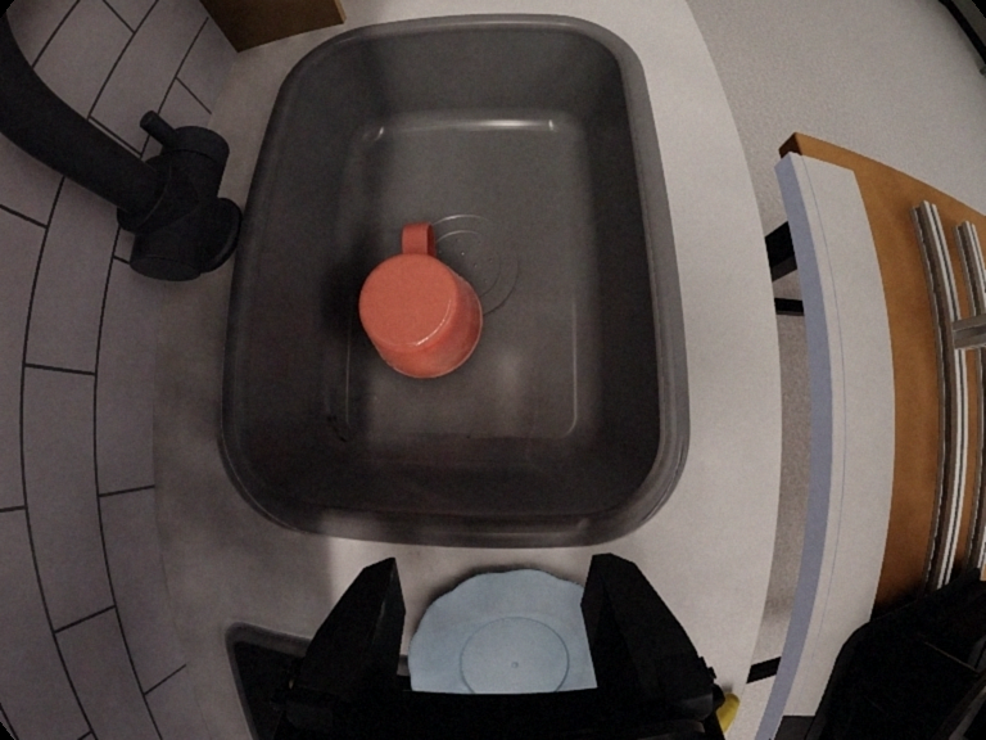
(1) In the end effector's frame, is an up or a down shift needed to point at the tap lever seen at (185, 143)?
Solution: up
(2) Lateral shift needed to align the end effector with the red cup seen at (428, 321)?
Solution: left 2.7 cm
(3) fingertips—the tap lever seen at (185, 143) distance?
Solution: 19.6 cm
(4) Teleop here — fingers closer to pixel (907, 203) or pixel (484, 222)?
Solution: pixel (484, 222)
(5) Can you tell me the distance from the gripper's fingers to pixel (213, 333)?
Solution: 15.0 cm
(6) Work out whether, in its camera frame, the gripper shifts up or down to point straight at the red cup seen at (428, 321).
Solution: up
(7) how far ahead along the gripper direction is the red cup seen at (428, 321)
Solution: 8.3 cm
